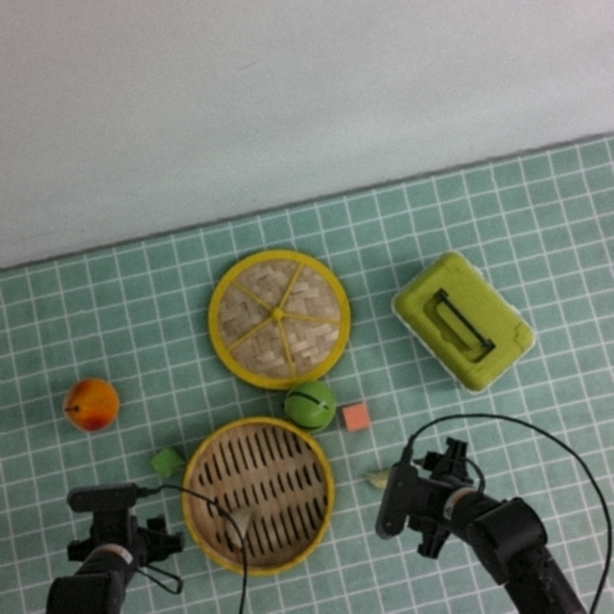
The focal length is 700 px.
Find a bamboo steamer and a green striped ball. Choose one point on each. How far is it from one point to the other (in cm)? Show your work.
Bamboo steamer: at (298, 460), depth ~ 104.1 cm
Green striped ball: at (312, 413), depth ~ 100.5 cm
Offset across the image ~ 7.8 cm
Depth offset = 104.1 - 100.5 = 3.6 cm
Straight-line distance = sqrt(offset across the image**2 + depth offset**2) = sqrt(7.8**2 + 3.6**2) = 8.6 cm
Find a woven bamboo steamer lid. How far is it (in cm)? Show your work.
Position in the image: (299, 330)
Edge pixels: (208, 319), (350, 319)
Size in the image = 350 - 208 = 142 px
Real size ~ 21.8 cm
Depth = focal length * real size / size in the image = 700 * 21.8 / 142 = 107.5 cm
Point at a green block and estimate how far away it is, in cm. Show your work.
Position in the image: (166, 461)
Edge pixels: (156, 470), (177, 452)
Size in the image = sqrt((177 - 156)**2 + (470 - 452)**2) = 28 px
Real size ~ 4.0 cm
Depth = focal length * real size / size in the image = 700 * 4.0 / 28 = 100.0 cm
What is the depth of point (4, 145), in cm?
72.8
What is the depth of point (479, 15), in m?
0.686
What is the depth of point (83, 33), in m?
0.569
